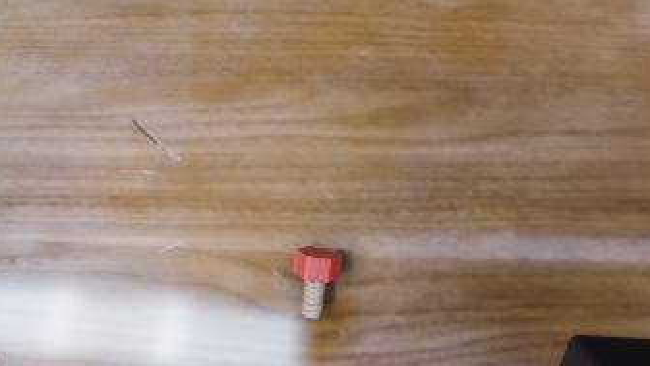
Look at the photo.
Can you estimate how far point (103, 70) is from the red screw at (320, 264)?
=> approx 17.3 centimeters
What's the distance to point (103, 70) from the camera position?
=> Looks like 32.2 centimeters.
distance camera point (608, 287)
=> 32.1 centimeters from the camera.
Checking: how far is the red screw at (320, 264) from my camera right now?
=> 29.3 centimeters or so.
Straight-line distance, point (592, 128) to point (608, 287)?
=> Straight line: 8.8 centimeters.
